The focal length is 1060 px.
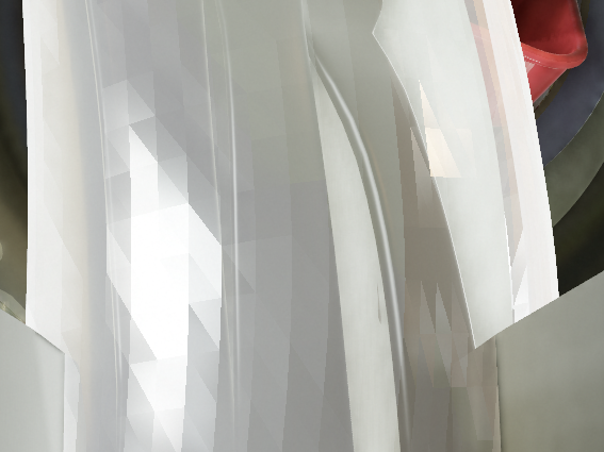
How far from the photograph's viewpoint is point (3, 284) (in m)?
0.155

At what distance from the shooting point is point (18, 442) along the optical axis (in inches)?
2.75

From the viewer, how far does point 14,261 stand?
6.82 inches

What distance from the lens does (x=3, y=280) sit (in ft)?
0.516

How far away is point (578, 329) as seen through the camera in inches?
2.34

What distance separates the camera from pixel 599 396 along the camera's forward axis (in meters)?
0.056

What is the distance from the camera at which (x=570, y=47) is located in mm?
190
